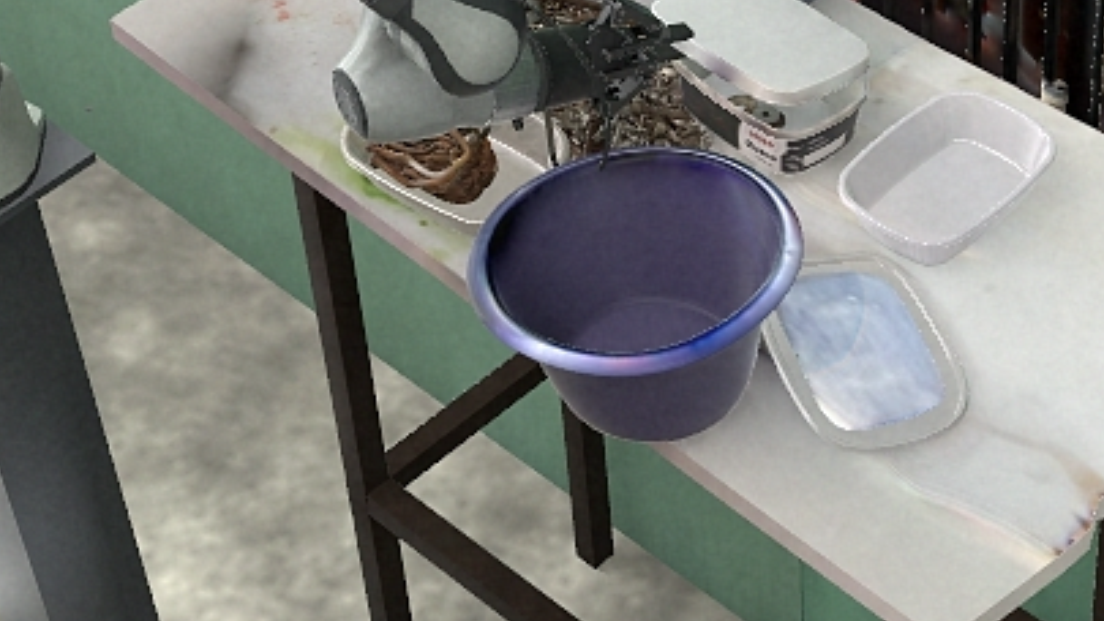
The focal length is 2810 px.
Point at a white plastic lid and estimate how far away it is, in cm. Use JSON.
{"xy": [753, 58], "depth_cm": 269.5}
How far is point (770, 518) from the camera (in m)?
2.454
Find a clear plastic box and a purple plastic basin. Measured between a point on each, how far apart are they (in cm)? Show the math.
Clear plastic box: at (947, 208), depth ≈ 272.1 cm
Purple plastic basin: at (680, 330), depth ≈ 261.6 cm
Offset in the image plane ≈ 28.0 cm
Depth offset = 272.1 − 261.6 = 10.5 cm
Distance = √(offset in the image plane² + depth offset²) = √(28.0² + 10.5²) = 29.9 cm
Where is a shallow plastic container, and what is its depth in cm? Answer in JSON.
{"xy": [849, 325], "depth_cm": 261.2}
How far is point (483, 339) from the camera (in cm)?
401.0
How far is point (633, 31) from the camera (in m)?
2.697
